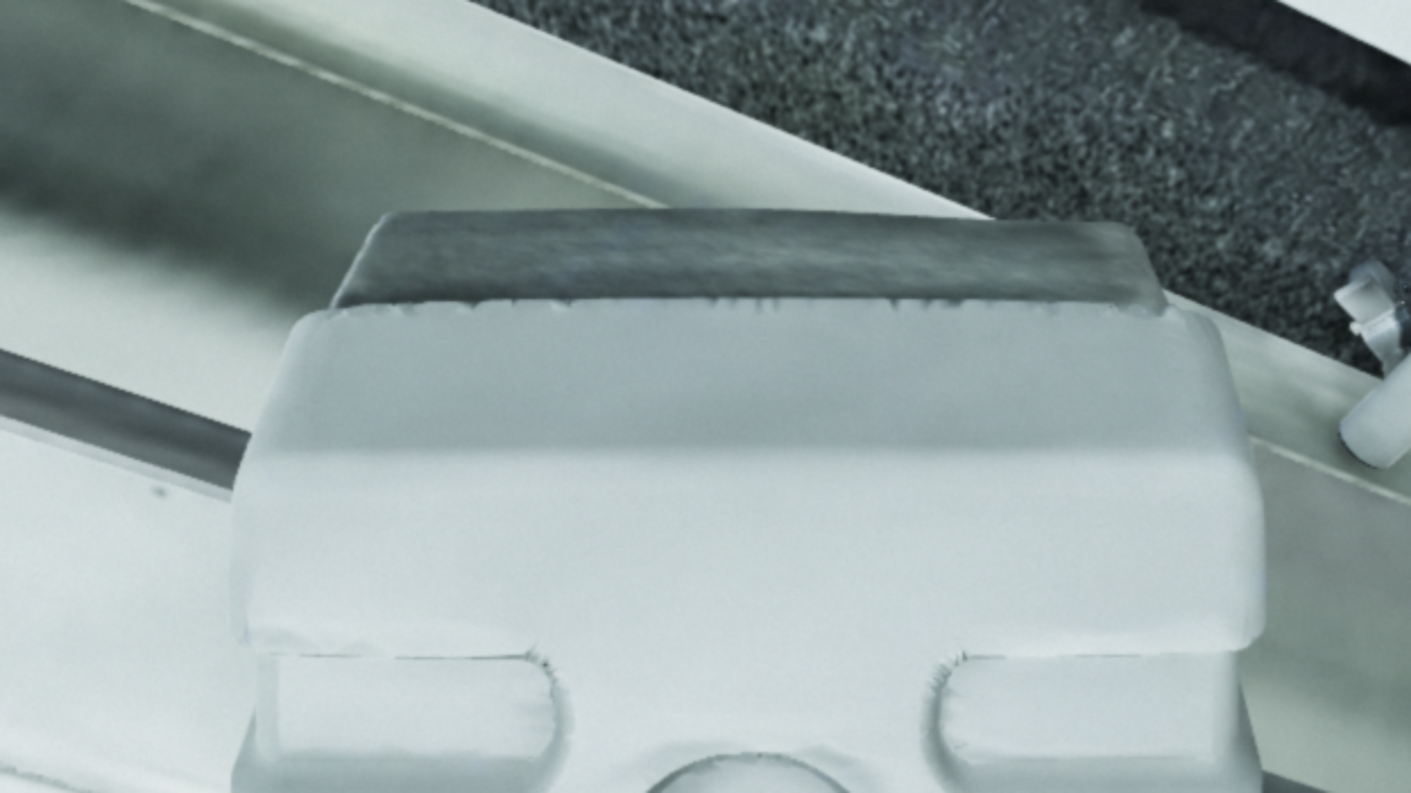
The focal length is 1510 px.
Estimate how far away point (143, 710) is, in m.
0.16
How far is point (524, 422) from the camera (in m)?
0.08
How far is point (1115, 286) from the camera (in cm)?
9.7
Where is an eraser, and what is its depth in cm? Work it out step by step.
Position in the image: (762, 633)
Edge pixels: (231, 780), (1260, 780)
Apparent span = 1260 − 231 = 1029 px
True span ≈ 5.3 cm
Distance = focal length × true span ÷ apparent span = 1510 × 5.3 ÷ 1029 = 7.8 cm
